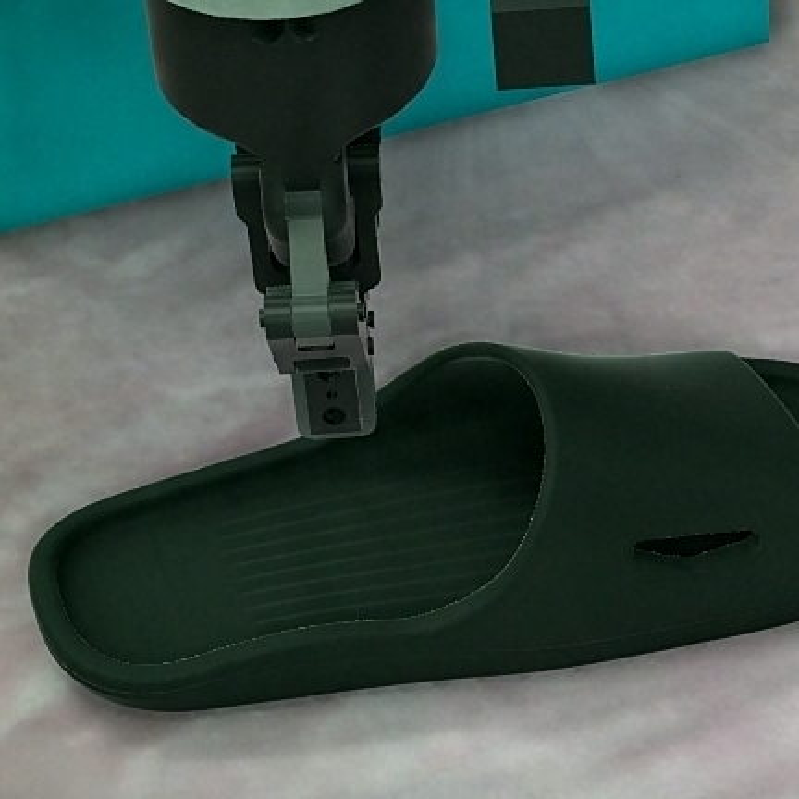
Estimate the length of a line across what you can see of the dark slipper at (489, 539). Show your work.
Physical size ~ 10.0 cm
Opposite edges: (467, 342), (505, 674)
Apparent size = sqrt((505 - 467)**2 + (674 - 342)**2) = 334 px
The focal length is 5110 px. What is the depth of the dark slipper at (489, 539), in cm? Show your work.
Depth = focal length * physical size / apparent size = 5110 * 10.0 / 334 = 153.0 cm
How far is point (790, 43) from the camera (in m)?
1.735
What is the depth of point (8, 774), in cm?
146.2
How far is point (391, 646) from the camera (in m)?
1.479
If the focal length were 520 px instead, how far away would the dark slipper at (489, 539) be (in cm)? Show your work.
Depth = focal length * physical size / apparent size = 520 * 10.0 / 334 = 15.6 cm
